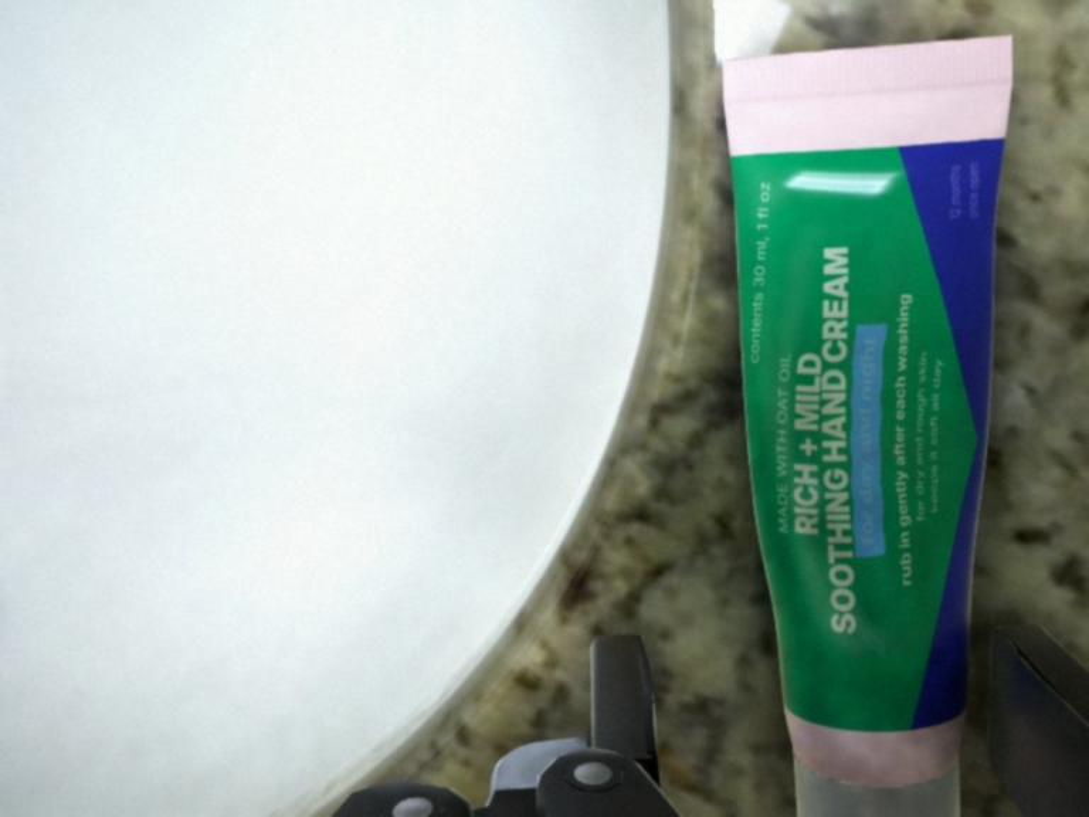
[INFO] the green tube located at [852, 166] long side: 10.0 cm
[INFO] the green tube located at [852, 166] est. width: 3.4 cm
